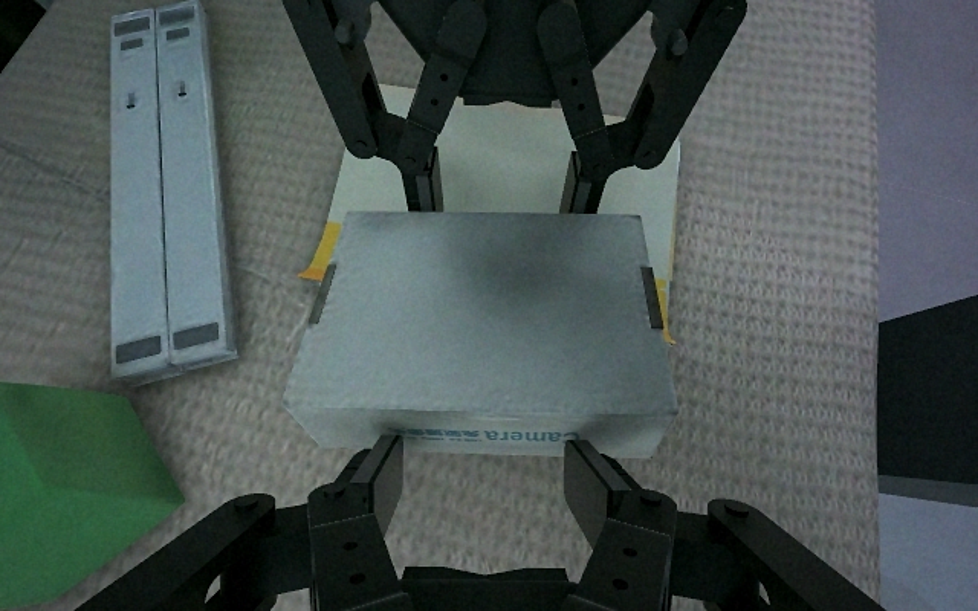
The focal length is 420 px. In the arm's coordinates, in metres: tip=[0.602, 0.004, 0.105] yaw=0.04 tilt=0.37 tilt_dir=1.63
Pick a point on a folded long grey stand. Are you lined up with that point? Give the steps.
Folded long grey stand: pixel (174, 107)
Spot straight below the gripper: (485, 454)
Offset right in the image ≈ -0.201 m
Offset up in the image ≈ 0.205 m
Image right, in the arm's axes = (cos(yaw), sin(yaw)) = (cos(0.04), sin(0.04)) = (0.999, 0.040)
Image up, in the arm's axes = (-sin(yaw), cos(yaw)) = (-0.040, 0.999)
Move = offset right × image right + offset up × image up = -0.201 × (0.999, 0.040) + 0.205 × (-0.040, 0.999) = (-0.209, 0.197) m
Goal = tip + move = (0.602, 0.004) + (-0.209, 0.197) = (0.393, 0.201) m
Distance to move = √((-0.209)² + 0.197²) = 0.287 m
Lined up (within 0.02 m)? 0.287 ≥ 0.02, so no
